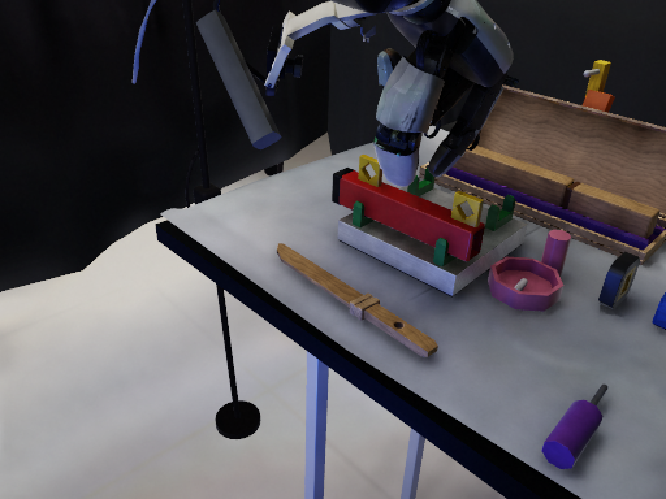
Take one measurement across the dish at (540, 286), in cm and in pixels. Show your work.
Real span ~ 6.1 cm
Edges: (495, 262), (561, 273)
Span in the image = sqrt((561 - 495)**2 + (273 - 262)**2) = 67 px
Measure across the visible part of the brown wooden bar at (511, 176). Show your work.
Real span ~ 3.0 cm
Edges: (508, 187), (517, 160)
Span in the image = sqrt((517 - 508)**2 + (187 - 160)**2) = 28 px
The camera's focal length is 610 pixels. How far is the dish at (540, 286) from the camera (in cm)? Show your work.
Distance = focal length * real span / span in the image = 610 * 6.1 / 67 = 55.5 cm
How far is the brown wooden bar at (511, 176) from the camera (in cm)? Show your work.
Distance = focal length * real span / span in the image = 610 * 3.0 / 28 = 65.4 cm
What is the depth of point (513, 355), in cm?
44.7
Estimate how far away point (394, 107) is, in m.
0.436
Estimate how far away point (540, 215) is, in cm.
61.0
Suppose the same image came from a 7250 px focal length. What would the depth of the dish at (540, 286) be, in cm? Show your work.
Distance = focal length * real span / span in the image = 7250 * 6.1 / 67 = 660.1 cm
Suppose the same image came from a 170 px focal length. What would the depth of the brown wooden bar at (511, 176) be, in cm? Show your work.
Distance = focal length * real span / span in the image = 170 * 3.0 / 28 = 18.2 cm
